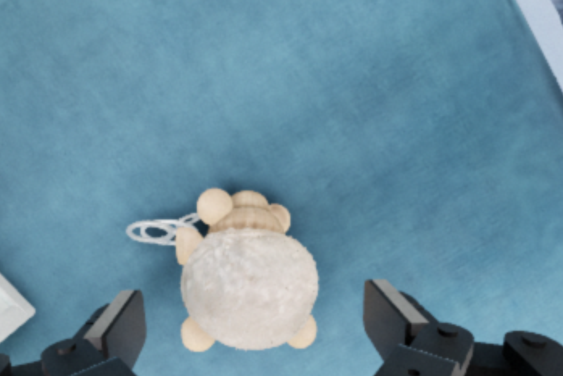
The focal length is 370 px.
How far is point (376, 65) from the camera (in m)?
0.188
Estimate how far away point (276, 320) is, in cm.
15.0
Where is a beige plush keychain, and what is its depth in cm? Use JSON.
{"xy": [249, 294], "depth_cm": 14.4}
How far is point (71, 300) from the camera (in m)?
0.213
